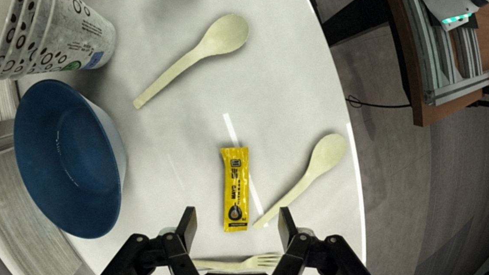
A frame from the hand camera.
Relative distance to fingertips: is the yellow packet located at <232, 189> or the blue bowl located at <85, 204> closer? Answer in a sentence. Given the yellow packet located at <232, 189> and the blue bowl located at <85, 204>, the closer one to the gripper is the yellow packet.
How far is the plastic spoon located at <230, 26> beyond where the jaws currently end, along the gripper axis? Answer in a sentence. The fingertips would draw level with the plastic spoon located at <230, 26> after a forward move of 58 mm.
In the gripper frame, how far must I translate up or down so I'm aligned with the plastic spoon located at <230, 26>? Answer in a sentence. Measured in the wrist cam image, the plastic spoon located at <230, 26>'s vertical distance from the end effector's aim line is 166 mm up.
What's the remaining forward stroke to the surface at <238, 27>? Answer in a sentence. The forward offset of the surface at <238, 27> from the gripper's fingertips along the approach axis is 57 mm.
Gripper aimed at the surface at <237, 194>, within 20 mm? yes
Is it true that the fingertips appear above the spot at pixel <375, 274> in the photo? Yes.
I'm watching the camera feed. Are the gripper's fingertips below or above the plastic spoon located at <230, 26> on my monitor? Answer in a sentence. The gripper's fingertips appear below the plastic spoon located at <230, 26> in the photo.
